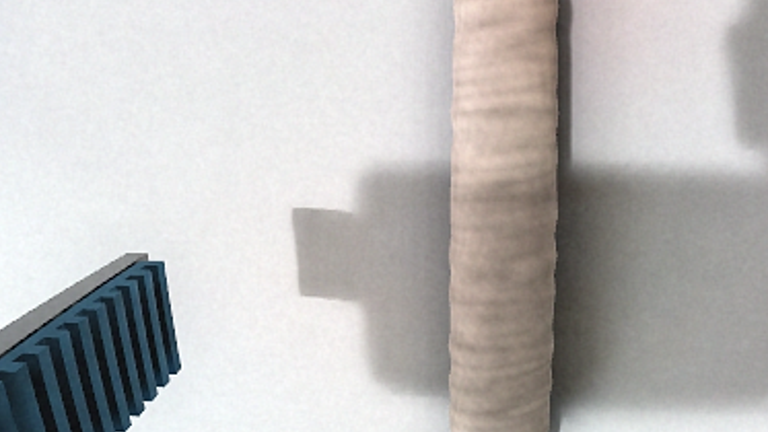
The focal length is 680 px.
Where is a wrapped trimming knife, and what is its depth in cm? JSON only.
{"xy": [513, 363], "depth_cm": 11.6}
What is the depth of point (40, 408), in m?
0.058
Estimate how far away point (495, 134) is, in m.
0.103
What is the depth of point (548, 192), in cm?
10.9
